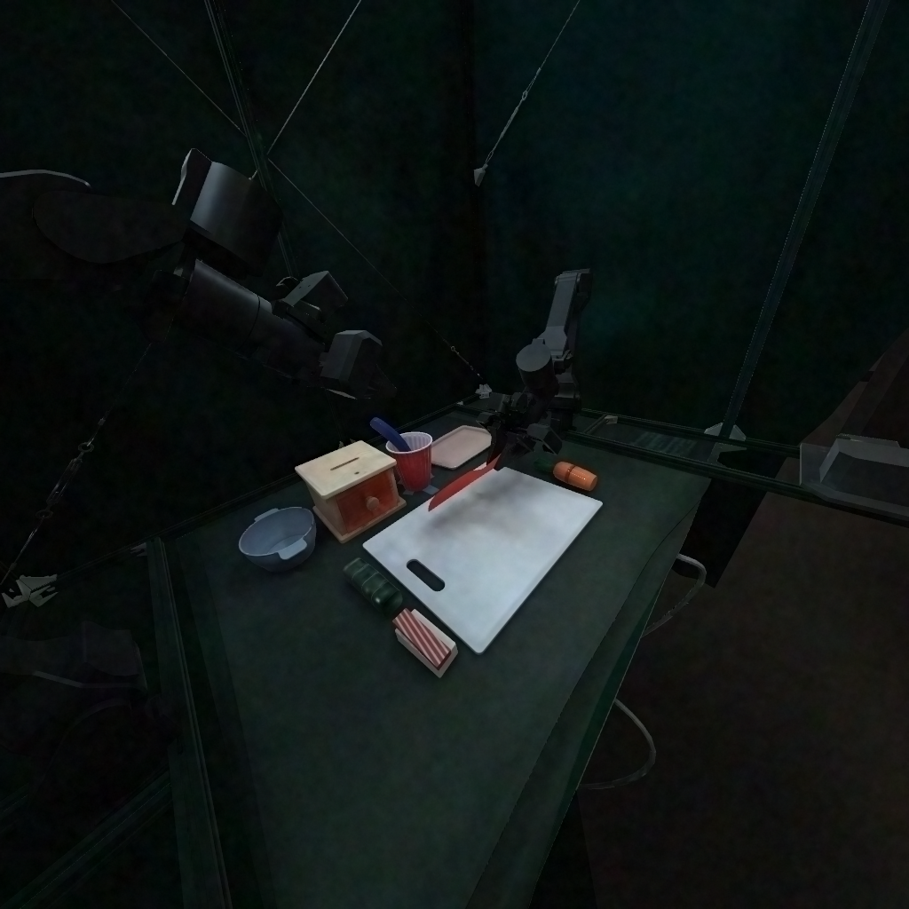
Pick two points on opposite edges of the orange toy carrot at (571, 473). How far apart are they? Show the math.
True span ≈ 14.2 cm
Edge pixels: (537, 458), (595, 485)
Span in the image = sqrt((595 - 537)^2 + (485 - 458)^2) = 64 px
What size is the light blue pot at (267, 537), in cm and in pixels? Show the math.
True span ≈ 12.0 cm
Edge pixels: (277, 508), (277, 572)
Span in the image = 572 - 508 = 64 px
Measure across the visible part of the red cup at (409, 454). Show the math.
True span ≈ 13.4 cm
Edge pixels: (409, 432), (409, 490)
Span in the image = 490 - 432 = 58 px
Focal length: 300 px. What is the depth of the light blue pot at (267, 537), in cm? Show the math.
Distance = focal length * true span / span in the image = 300 * 12.0 / 64 = 56.2 cm
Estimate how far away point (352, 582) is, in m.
0.449
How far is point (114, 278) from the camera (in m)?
0.195
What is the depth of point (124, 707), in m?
0.244
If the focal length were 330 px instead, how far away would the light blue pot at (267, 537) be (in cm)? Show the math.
Distance = focal length * true span / span in the image = 330 * 12.0 / 64 = 61.9 cm
